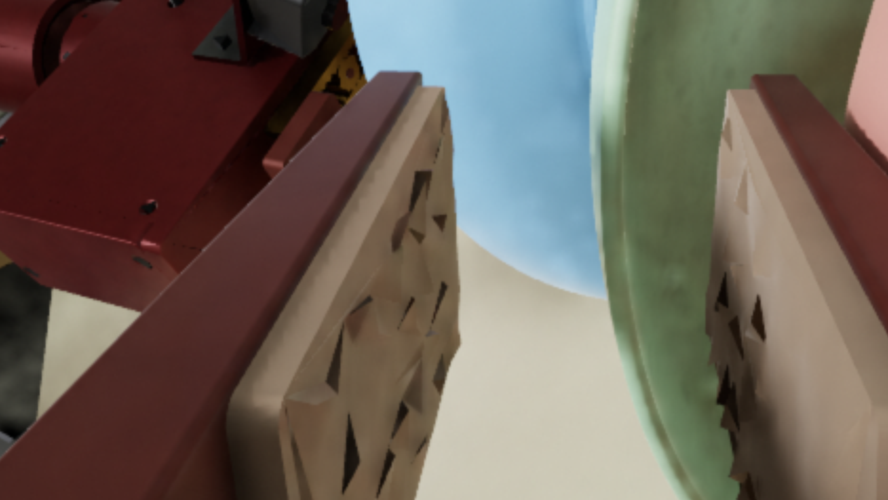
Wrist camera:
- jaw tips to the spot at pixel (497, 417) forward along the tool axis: 172 mm
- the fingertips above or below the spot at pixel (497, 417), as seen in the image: above
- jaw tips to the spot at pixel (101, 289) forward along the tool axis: 133 mm
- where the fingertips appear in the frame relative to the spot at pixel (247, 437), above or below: above
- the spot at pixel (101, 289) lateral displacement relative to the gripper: left by 131 mm
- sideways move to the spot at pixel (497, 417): left by 30 mm
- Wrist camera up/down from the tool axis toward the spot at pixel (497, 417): down
